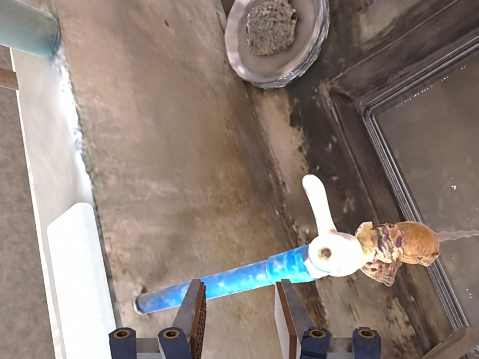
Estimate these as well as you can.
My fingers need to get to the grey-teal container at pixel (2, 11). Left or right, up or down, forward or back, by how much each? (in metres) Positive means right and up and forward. (-0.258, 0.204, 0.284)
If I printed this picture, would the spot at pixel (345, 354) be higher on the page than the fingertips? No
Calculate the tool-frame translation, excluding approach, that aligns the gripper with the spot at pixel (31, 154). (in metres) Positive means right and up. (-0.273, 0.041)
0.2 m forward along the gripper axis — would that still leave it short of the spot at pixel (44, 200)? Yes
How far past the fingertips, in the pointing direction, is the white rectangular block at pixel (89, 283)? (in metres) 0.173
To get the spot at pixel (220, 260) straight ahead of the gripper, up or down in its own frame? down
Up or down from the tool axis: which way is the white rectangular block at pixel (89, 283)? down
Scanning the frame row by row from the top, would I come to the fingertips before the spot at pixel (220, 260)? No
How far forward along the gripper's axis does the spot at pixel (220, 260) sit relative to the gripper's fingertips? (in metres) 0.314
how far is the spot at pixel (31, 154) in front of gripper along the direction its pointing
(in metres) 0.344
